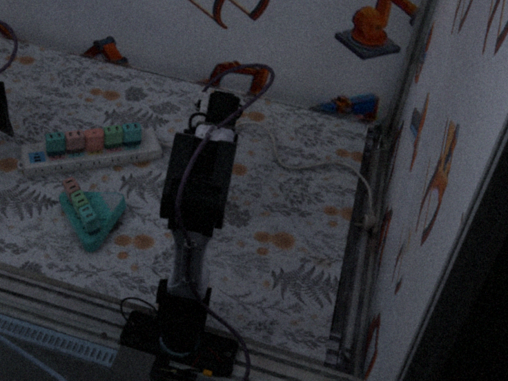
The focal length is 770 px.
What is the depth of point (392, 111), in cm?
183.5
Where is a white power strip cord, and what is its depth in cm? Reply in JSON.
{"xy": [366, 220], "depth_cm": 164.2}
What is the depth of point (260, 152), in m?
1.769
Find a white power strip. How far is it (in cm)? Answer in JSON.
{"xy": [87, 160], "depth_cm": 167.5}
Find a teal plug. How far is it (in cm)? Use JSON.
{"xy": [90, 225], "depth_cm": 147.5}
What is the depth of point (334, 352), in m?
1.389
